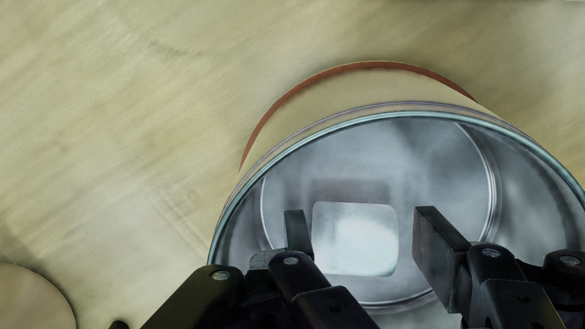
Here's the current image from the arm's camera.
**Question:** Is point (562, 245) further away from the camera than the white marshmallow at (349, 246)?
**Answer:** No

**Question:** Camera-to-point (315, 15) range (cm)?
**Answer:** 18.7

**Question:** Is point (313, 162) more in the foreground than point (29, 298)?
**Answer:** Yes

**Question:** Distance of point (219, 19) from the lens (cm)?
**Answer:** 18.9

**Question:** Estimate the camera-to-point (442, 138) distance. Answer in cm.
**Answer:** 17.7

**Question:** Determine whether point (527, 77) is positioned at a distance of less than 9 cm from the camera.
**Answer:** No

